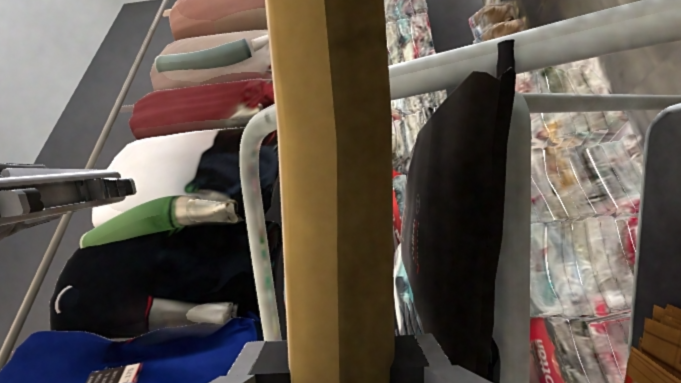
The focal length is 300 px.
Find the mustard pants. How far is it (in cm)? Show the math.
Pixel: (346, 272)
Endpoints: (280, 180), (392, 176)
Apparent size = sqrt((392 - 280)^2 + (180 - 176)^2) = 112 px
True size: about 2.2 cm
Depth = focal length * true size / apparent size = 300 * 2.2 / 112 = 5.9 cm
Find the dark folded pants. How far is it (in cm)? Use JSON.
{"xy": [468, 187], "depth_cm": 16.8}
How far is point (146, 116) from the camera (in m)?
1.264
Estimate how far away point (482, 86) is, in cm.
15.7
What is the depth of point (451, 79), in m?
0.220
